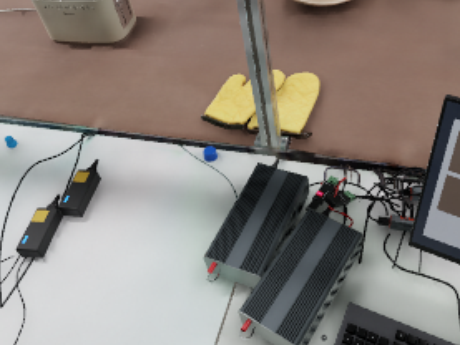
i wonder if the power supply located at (318, 259) is wider than 0.058 m
a. No
b. Yes
=> b. Yes
Need to know how long the power supply located at (318, 259) is before moving on.
a. 0.474 m
b. 0.128 m
c. 0.246 m
d. 0.913 m
=> c. 0.246 m
Along the viewing direction, how far away is the power supply located at (318, 259)?
a. 0.191 m
b. 0.901 m
c. 1.957 m
d. 0.415 m
=> b. 0.901 m
